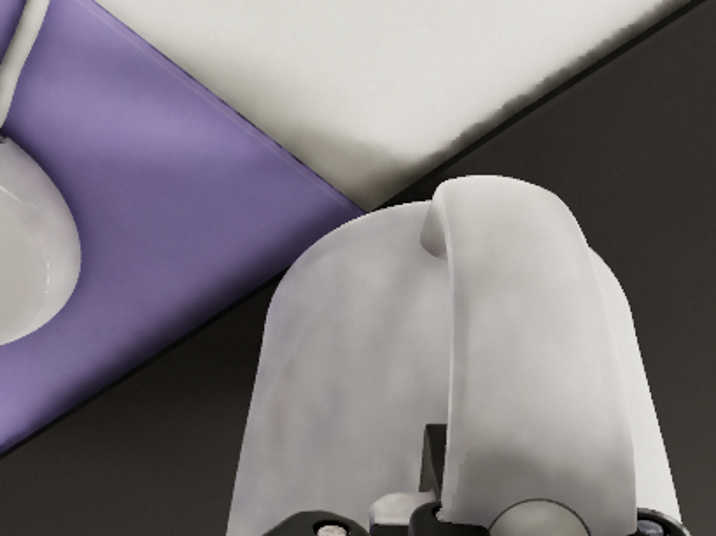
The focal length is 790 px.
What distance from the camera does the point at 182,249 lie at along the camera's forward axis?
34.1 centimetres

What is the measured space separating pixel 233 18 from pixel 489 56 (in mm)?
90

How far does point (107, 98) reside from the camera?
294 mm

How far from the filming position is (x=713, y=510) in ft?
1.496

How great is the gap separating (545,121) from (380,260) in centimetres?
9.6

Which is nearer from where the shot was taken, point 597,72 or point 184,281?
point 597,72

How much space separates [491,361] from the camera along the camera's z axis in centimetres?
12.9

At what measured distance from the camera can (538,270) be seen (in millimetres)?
142

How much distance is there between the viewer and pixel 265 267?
34.7 centimetres

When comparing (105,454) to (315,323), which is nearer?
(315,323)

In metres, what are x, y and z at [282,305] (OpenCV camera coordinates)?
(-0.024, 0.012, 0.256)

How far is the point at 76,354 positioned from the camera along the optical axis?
386 millimetres

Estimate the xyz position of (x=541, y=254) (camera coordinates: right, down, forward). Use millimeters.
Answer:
(34, -2, 145)

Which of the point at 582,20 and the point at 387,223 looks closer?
the point at 387,223

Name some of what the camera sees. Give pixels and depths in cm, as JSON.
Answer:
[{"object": "kettle cord", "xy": [0, 93], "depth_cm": 28.6}]

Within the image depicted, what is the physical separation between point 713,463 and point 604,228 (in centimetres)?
18.7

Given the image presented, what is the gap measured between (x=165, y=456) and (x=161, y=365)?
0.240 ft

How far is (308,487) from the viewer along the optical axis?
186mm
